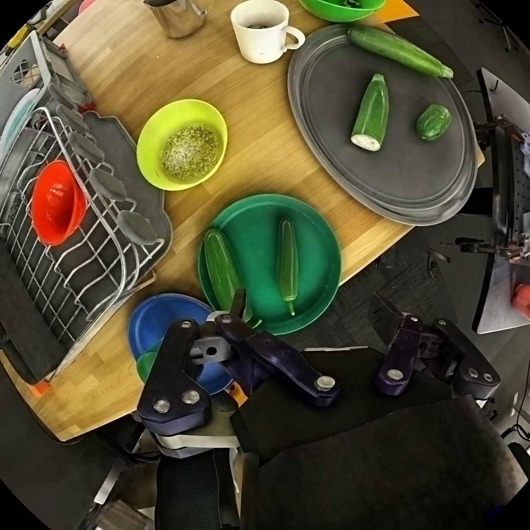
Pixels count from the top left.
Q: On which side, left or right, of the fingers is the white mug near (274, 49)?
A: Left.
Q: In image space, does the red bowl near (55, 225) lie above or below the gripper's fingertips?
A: Above.
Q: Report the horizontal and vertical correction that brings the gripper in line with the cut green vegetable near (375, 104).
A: 0.109 m to the right and 0.194 m up.
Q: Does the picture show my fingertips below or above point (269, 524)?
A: Above.
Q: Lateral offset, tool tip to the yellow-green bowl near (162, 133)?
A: 0.173 m to the left.
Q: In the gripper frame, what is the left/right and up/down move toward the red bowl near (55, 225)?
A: 0.331 m to the left and 0.051 m up.
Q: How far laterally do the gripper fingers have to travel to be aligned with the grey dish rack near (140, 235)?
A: 0.141 m to the left.
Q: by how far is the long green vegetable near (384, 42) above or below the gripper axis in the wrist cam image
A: 0.323 m up.
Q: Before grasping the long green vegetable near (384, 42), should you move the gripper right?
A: Yep.
